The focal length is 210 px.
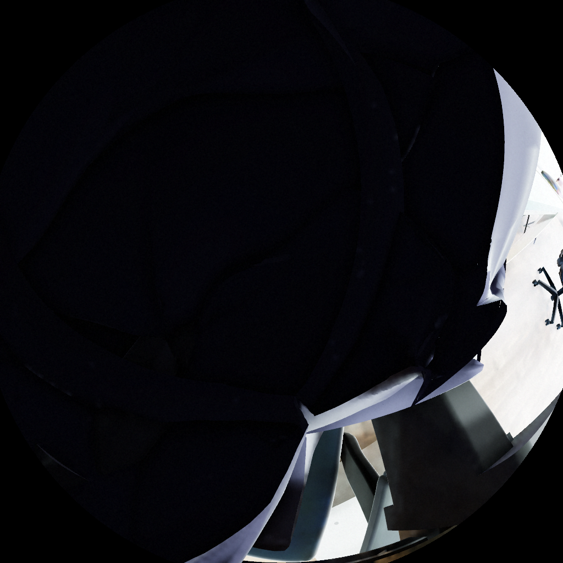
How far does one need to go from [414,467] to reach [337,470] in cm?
36.1

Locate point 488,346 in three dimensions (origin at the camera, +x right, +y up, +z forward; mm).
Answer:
(1172, -369, 711)

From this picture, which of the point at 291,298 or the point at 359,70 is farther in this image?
the point at 291,298

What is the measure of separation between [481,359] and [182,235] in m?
1.343

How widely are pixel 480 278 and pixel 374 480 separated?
1.048ft

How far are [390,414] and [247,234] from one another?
4.6 centimetres

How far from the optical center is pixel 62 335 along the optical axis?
0.030ft

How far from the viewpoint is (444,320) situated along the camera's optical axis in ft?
0.047

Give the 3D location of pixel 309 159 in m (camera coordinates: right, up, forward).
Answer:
(0.006, 0.024, 0.036)

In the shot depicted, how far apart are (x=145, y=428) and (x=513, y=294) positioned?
192.8 centimetres

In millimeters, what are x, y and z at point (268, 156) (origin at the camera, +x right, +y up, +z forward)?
(-3, 25, 36)

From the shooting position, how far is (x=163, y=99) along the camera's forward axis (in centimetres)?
1.9

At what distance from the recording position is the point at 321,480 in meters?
0.218

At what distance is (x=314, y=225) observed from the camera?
0.041 metres

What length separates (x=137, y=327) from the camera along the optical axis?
0.092ft

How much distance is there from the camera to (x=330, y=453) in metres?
0.243

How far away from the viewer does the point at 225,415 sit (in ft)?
0.068

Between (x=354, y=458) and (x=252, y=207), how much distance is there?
37.9cm

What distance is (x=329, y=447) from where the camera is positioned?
0.818ft
